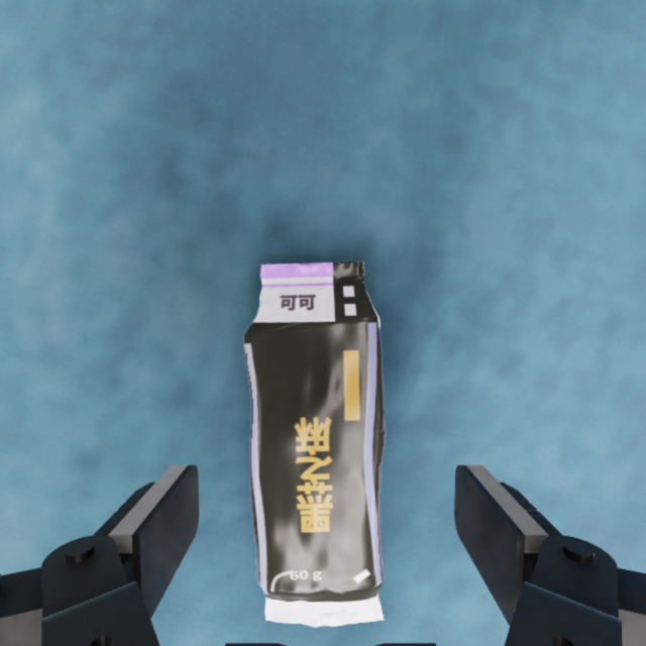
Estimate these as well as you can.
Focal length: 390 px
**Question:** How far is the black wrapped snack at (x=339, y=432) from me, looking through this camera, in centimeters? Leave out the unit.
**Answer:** 14.4

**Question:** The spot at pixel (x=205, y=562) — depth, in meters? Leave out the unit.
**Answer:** 0.187

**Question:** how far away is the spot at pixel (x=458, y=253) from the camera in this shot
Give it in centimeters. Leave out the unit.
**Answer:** 17.8

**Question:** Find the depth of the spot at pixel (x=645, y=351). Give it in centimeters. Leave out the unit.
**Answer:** 18.1

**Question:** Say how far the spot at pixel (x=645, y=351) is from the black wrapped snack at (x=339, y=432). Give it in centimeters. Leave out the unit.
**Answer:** 15.2

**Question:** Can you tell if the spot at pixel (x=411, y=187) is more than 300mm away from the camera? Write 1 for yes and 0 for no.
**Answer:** 0

